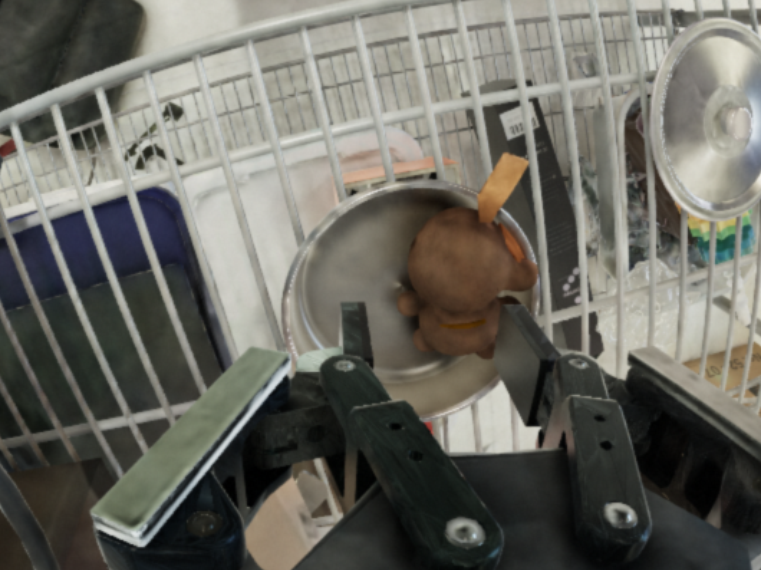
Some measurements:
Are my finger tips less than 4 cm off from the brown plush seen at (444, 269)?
yes
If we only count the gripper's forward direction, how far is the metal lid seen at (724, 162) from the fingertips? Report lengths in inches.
2.5 in
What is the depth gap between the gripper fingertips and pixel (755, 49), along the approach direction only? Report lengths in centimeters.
6.6 cm
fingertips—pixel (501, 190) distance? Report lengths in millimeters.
53 mm
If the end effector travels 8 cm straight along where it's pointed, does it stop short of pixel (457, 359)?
no
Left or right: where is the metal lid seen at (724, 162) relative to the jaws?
right
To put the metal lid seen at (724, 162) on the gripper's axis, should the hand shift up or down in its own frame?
up
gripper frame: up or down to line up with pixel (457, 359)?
down
